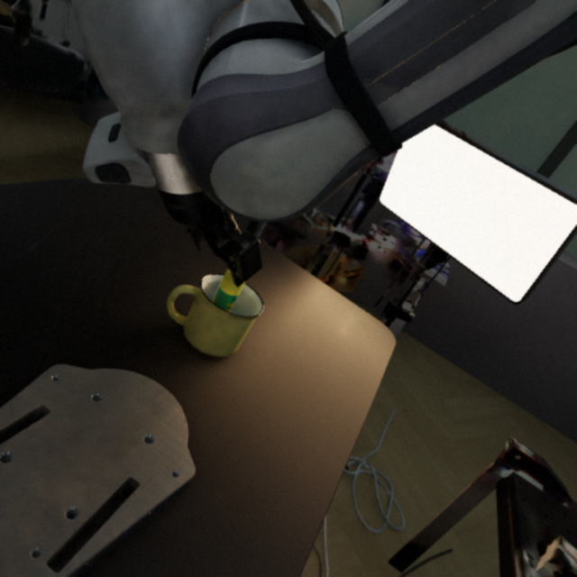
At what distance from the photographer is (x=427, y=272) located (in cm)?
151.2

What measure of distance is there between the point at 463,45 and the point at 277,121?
0.300 ft

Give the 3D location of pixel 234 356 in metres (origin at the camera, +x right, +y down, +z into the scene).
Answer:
(-0.079, 0.100, 0.670)

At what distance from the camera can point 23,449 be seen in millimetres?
397

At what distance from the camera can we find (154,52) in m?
0.286

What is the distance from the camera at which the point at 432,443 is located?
6.699ft

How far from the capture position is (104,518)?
0.393 meters

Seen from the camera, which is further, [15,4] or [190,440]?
[15,4]

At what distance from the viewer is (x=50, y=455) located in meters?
0.404

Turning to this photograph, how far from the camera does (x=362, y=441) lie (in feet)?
5.996

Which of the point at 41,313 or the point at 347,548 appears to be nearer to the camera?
the point at 41,313

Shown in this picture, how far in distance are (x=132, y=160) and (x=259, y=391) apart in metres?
0.370

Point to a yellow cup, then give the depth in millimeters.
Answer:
(222, 334), 618 millimeters

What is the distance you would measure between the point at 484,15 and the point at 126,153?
11.08 inches

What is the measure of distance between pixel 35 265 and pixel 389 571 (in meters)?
1.350

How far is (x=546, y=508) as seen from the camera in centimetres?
54.2

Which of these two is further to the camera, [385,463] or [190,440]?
[385,463]

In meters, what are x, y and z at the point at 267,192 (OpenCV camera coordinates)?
(-0.012, -0.055, 0.259)
